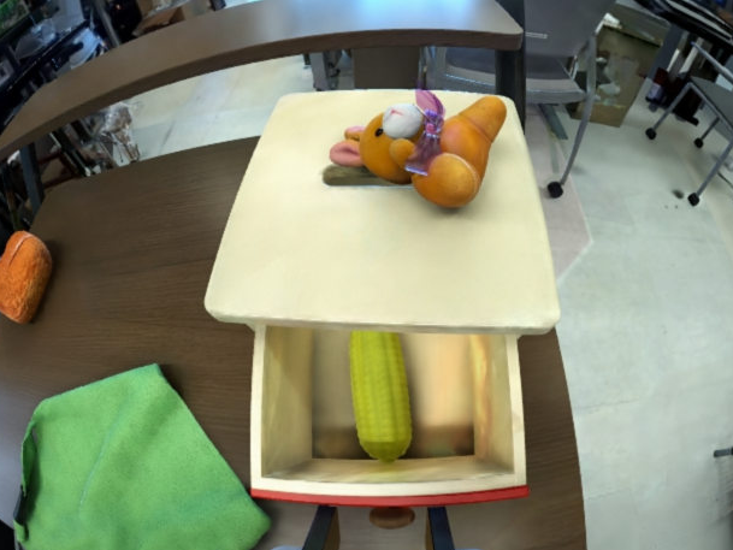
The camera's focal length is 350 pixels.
In camera coordinates, the spot at (x=548, y=36) has a depth of 26.8 in.
The distance between the lens and the orange toy at pixel (x=445, y=164) is 4.5 in.
The camera sees the spot at (x=72, y=223) at a depth of 13.1 in.
